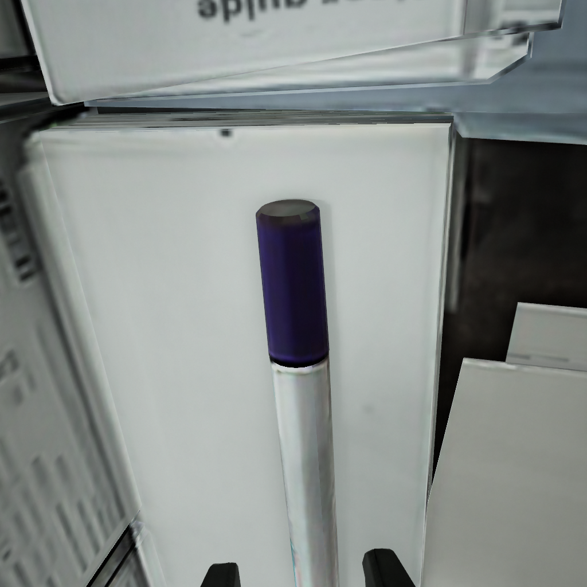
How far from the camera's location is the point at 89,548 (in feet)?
0.459

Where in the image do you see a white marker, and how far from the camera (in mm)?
(306, 392), 107 mm

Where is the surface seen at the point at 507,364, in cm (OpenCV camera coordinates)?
(4.8, 1.6, 11.4)

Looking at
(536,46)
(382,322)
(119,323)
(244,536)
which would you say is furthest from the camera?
(244,536)

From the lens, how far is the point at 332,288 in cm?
10.8

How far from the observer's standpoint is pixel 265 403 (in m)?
0.128

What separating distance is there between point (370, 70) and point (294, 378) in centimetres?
6.0

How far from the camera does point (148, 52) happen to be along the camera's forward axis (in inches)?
3.64

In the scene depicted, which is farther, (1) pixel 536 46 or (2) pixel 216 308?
(2) pixel 216 308

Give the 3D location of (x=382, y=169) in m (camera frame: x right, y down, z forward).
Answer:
(0.016, -0.022, 0.094)

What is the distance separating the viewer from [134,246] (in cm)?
11.8

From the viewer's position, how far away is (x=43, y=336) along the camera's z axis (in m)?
0.118

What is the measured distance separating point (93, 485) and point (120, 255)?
6.5cm

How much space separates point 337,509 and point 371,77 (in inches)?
4.21

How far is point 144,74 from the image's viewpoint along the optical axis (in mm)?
94

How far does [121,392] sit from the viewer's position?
14.2cm

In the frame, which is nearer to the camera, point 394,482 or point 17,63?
point 17,63

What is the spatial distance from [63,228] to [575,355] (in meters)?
0.120
